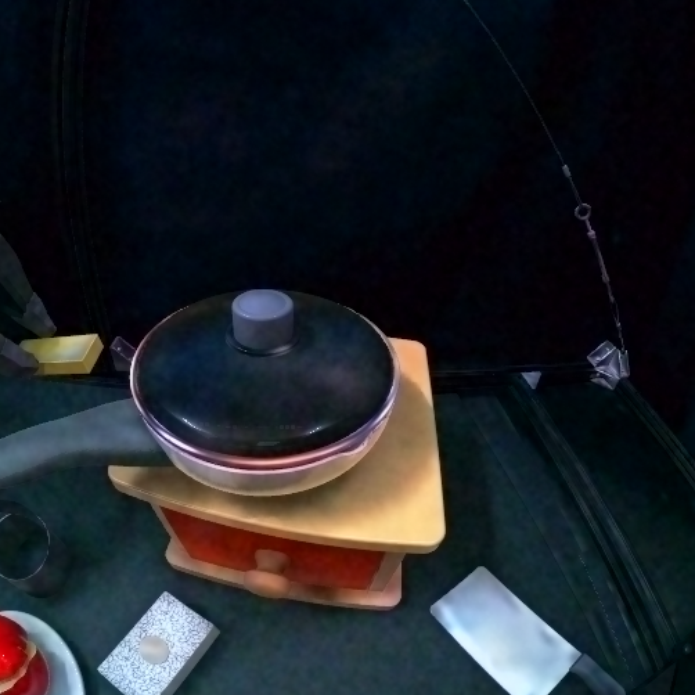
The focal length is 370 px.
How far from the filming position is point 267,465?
0.370 ft

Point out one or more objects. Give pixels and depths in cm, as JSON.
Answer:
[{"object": "frying pan", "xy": [126, 432], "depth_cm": 11.8}, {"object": "cookware", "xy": [220, 392], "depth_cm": 12.5}, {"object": "small white box", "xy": [176, 629], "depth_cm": 15.0}, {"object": "yellow block", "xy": [78, 349], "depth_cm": 18.6}, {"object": "toy cleaver", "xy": [514, 651], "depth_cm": 16.1}]

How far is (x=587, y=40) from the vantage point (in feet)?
0.64

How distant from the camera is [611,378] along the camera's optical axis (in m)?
0.40

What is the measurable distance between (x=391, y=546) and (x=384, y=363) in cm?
7.6

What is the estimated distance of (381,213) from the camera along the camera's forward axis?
28.2cm

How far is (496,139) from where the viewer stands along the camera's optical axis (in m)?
0.25

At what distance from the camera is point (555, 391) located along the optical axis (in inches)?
15.54

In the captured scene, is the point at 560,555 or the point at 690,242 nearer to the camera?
the point at 560,555

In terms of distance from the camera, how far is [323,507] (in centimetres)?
14.2

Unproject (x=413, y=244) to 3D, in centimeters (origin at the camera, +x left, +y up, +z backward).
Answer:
(-5.6, 8.7, -30.1)

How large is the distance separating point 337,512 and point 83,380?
0.32 m

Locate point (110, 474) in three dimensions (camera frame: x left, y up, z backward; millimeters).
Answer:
(106, -59, -136)

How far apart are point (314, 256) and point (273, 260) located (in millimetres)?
35

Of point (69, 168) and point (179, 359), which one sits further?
point (69, 168)

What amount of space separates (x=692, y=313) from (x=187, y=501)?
486 millimetres

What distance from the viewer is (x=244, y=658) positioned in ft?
0.52

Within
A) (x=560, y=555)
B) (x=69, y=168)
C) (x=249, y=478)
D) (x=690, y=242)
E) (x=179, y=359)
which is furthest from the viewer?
(x=690, y=242)
